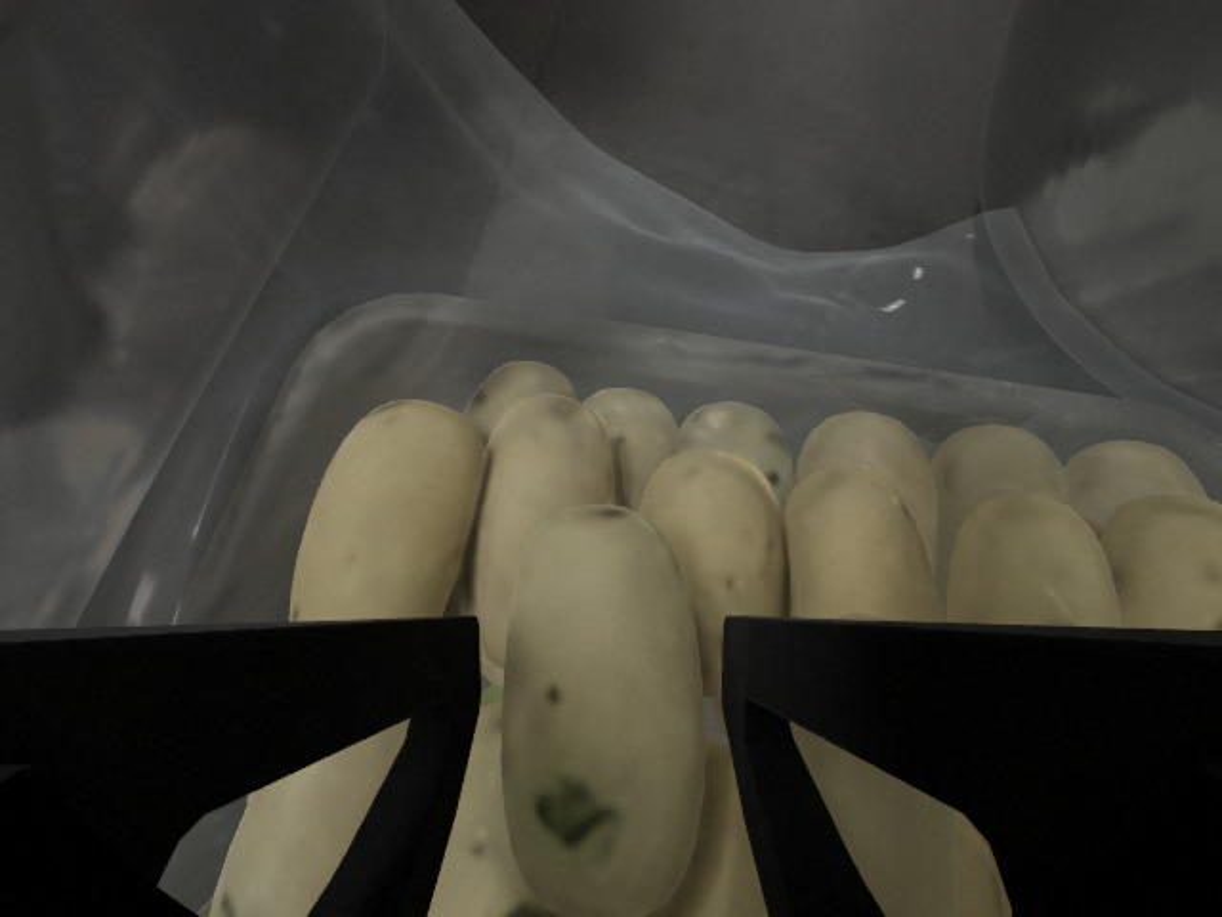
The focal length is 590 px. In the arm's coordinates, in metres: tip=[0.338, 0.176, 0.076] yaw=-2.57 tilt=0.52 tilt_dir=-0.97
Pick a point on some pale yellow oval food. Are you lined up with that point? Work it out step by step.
Pale yellow oval food: pixel (386, 547)
Spot straight below the gripper: (603, 665)
Offset right in the image ~ -0.041 m
Offset up in the image ~ 0.021 m
Image right, in the arm's axes = (cos(yaw), sin(yaw)) = (cos(-2.57), sin(-2.57)) = (-0.841, -0.541)
Image up, in the arm's axes = (-sin(yaw), cos(yaw)) = (0.541, -0.841)
Move = offset right * image right + offset up * image up = -0.041 * (-0.841, -0.541) + 0.021 * (0.541, -0.841) = (0.046, 0.005) m
New position = tip + move = (0.338, 0.176) + (0.046, 0.005) = (0.384, 0.181) m
Length of the move = sqrt(0.046**2 + 0.005**2) = 0.046 m
Lined up (within 0.02 m)? 0.046 >= 0.02, so no
